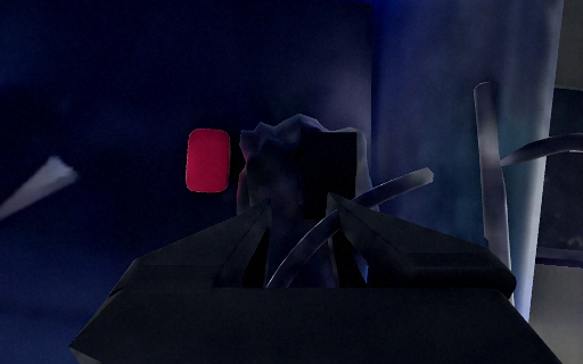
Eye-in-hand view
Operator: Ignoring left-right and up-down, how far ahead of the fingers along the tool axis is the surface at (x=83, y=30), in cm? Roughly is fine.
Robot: Around 18 centimeters to go.
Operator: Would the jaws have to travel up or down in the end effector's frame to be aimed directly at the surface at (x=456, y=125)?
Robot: Shift up.
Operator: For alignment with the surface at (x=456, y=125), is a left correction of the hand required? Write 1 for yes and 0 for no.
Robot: 0
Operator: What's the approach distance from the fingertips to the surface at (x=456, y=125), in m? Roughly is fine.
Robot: Still 0.01 meters.
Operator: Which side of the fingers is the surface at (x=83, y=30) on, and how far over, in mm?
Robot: It's 202 millimeters left.
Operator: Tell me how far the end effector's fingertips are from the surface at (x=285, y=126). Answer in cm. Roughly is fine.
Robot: The surface at (x=285, y=126) is 6 centimeters away.
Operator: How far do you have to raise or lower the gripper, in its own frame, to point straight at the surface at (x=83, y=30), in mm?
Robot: Go 83 millimeters up.
